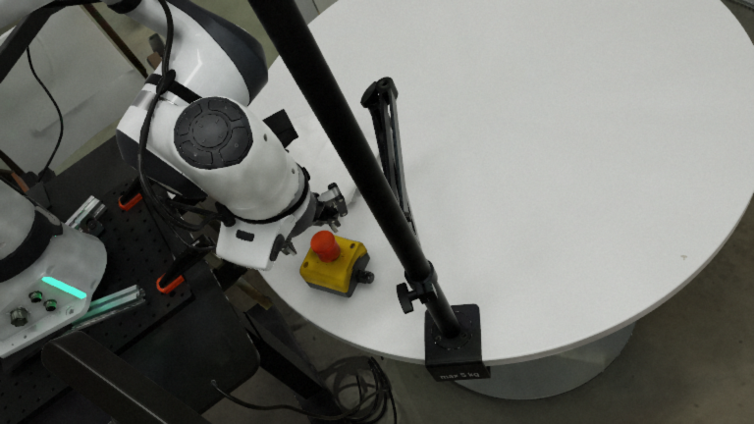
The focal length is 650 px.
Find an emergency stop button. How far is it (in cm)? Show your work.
Position in the image: (328, 274)
Opposite edges: (306, 254), (374, 277)
Size in the image = sqrt((374 - 306)**2 + (277 - 254)**2) = 72 px
Real size ~ 10.7 cm
Distance = focal length * real size / size in the image = 650 * 10.7 / 72 = 96.6 cm
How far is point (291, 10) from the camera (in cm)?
42.8
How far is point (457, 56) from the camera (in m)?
1.184
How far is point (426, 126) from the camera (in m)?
1.117
